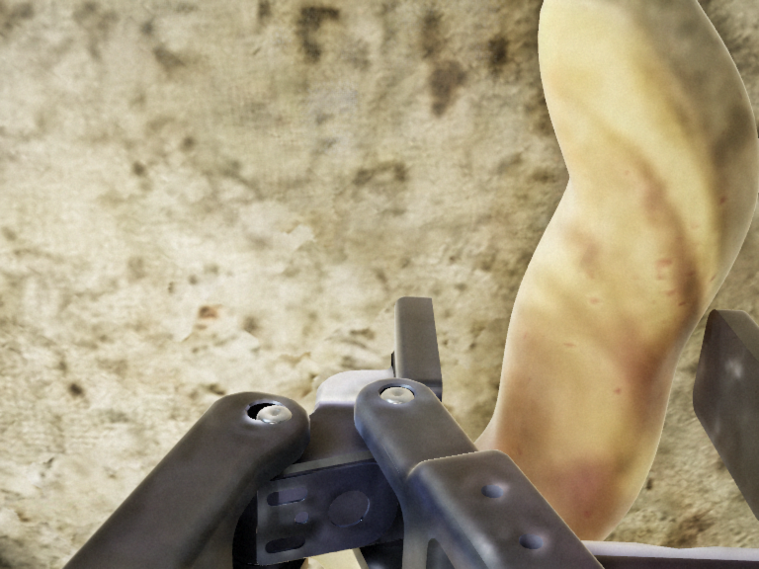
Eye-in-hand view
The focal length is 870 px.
Prompt: remaining end effector advance to the spot at (x=26, y=461) (centimeters)?
Response: About 2.5 cm

Prompt: How far is the fingertip position from the spot at (x=412, y=267) (centimeters)?
Response: About 3.7 cm

Prompt: Operator here: in the gripper camera, should I jog up or down to aim at the spot at (x=26, y=461)?
Response: Down

Prompt: How far off is the spot at (x=32, y=513) from the fingertips in each gripper direction (centimeters)?
Response: 12.7 cm to the left, then 6.5 cm down, then 2.9 cm forward

